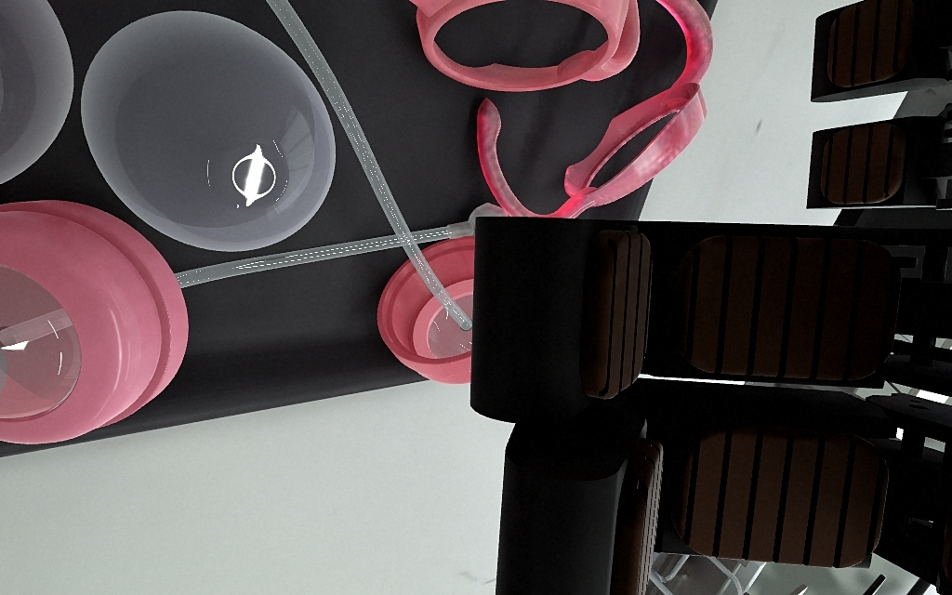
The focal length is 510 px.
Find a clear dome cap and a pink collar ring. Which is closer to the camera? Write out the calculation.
Clear dome cap: pixel (177, 146), depth ≈ 10.9 cm
Pink collar ring: pixel (424, 338), depth ≈ 20.8 cm
Comparison: 10.9 < 20.8
Answer: clear dome cap
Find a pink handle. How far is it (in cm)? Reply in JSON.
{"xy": [488, 129], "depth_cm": 19.2}
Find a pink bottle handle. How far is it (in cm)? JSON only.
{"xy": [609, 57], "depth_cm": 16.4}
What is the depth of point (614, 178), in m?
0.191
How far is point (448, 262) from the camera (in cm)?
21.5
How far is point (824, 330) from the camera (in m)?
0.063
